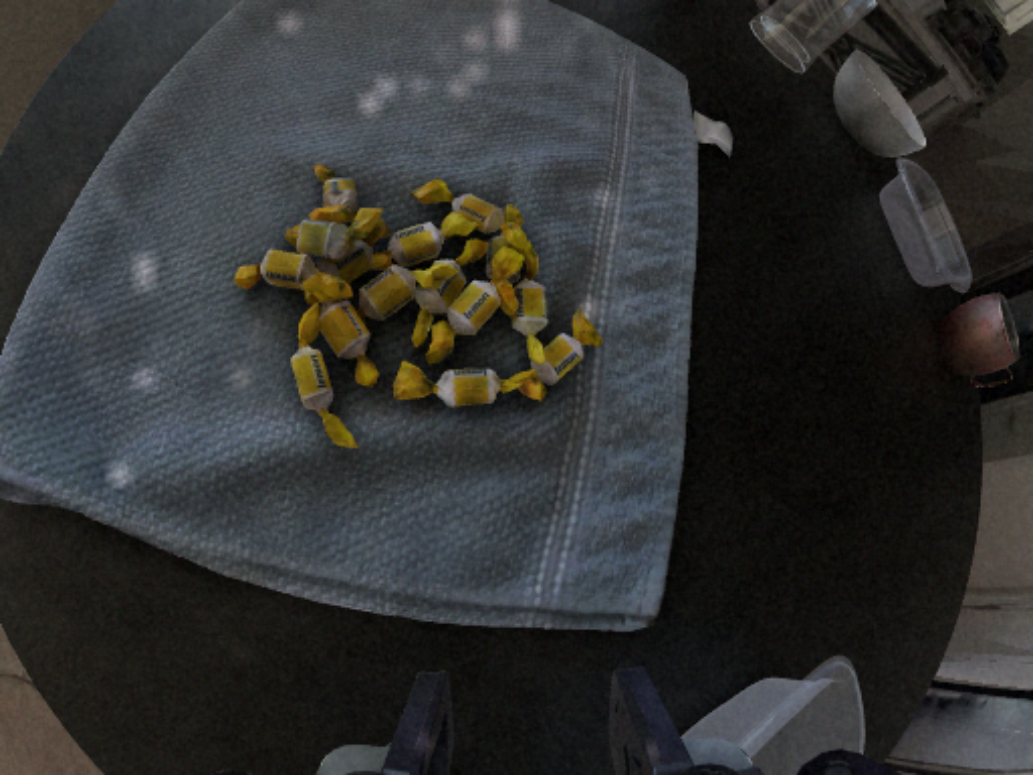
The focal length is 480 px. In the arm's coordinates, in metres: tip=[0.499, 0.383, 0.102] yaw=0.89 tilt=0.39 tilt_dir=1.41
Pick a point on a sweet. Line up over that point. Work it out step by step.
Sweet: at (341, 190)
Going straight down, the gripper lands at: (447, 614)
Error right in the image ≈ -0.056 m
Error up in the image ≈ 0.173 m
Image right, in the arm's axes = (cos(yaw), sin(yaw)) = (cos(0.89), sin(0.89)) = (0.629, 0.777)
Image up, in the arm's axes = (-sin(yaw), cos(yaw)) = (-0.777, 0.629)
Move = error right · image right + error up · image up = -0.056 · (0.629, 0.777) + 0.173 · (-0.777, 0.629) = (-0.170, 0.065) m
Target = tip + move = (0.499, 0.383) + (-0.170, 0.065) = (0.329, 0.448) m
Distance to move = √((-0.170)² + 0.065²) = 0.182 m
Lined up already (within 0.02 m)? 0.182 ≥ 0.02, so no
